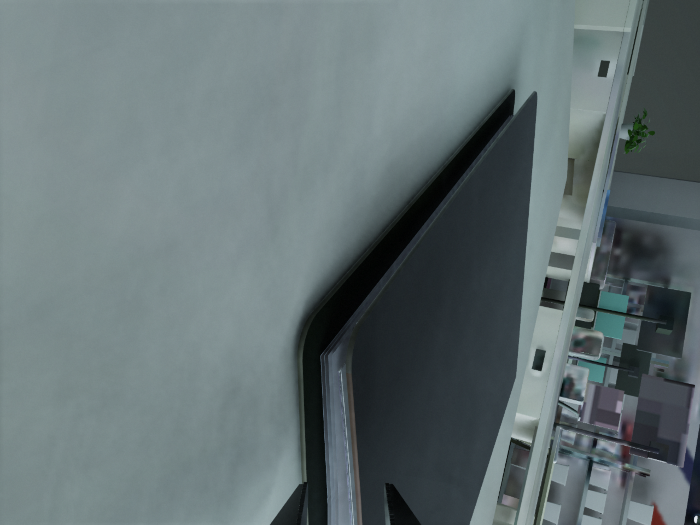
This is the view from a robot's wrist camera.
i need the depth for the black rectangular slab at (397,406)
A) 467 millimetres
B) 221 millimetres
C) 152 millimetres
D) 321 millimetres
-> B
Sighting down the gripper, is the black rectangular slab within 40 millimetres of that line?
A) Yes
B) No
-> A
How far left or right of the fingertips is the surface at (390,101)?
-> Right by 15 millimetres.
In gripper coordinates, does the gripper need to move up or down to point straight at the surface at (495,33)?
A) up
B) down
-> A
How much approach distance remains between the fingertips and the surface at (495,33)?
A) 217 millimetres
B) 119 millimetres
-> A
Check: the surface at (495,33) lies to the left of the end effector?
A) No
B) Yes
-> A
